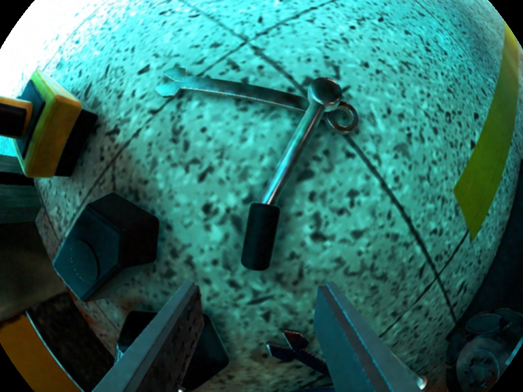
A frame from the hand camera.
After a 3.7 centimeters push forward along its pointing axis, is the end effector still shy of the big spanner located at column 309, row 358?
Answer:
Yes
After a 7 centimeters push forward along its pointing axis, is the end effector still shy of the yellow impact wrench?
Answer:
No
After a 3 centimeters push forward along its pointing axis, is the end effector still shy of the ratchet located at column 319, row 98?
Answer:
Yes
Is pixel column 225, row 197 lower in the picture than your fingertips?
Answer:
No
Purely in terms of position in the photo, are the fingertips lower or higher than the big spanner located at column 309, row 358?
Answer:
Higher
